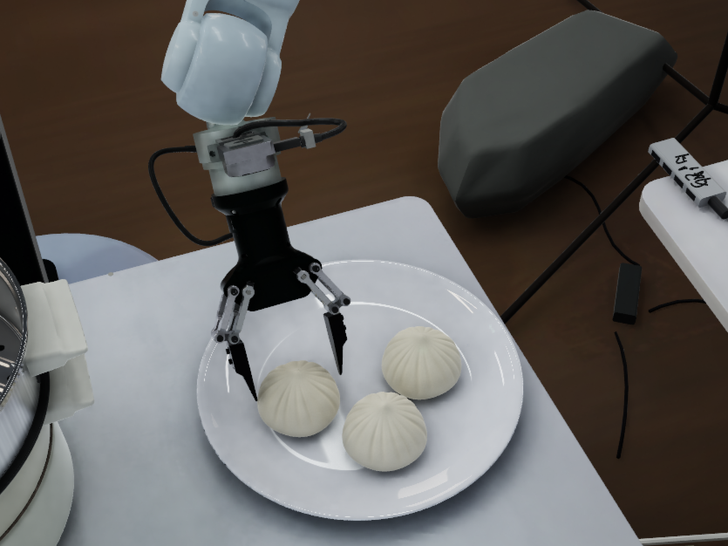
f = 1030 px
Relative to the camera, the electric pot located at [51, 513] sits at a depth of 870 mm.
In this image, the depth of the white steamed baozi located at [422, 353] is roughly 976 mm.
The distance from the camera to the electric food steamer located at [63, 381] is 846 mm.
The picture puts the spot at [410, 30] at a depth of 2807 mm.
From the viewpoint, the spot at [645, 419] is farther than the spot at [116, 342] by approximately 848 mm.
